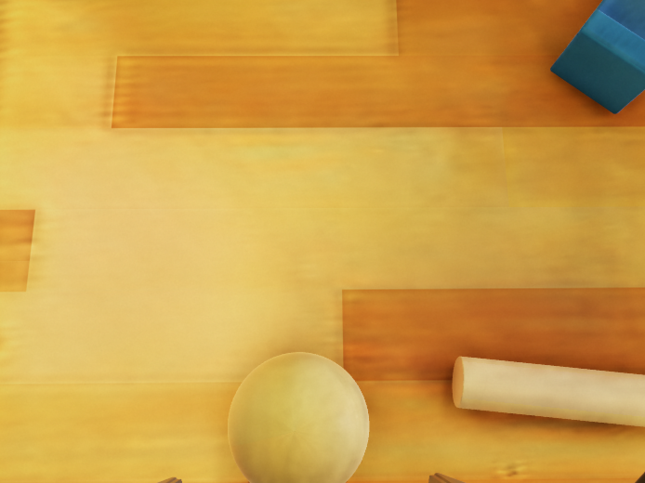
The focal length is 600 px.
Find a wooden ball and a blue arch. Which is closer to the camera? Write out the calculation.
Wooden ball: at (304, 395), depth ≈ 16.1 cm
Blue arch: at (614, 60), depth ≈ 20.2 cm
Comparison: 16.1 < 20.2
Closer: wooden ball
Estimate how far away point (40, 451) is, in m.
0.193
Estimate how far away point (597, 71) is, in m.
0.211
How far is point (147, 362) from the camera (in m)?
0.201
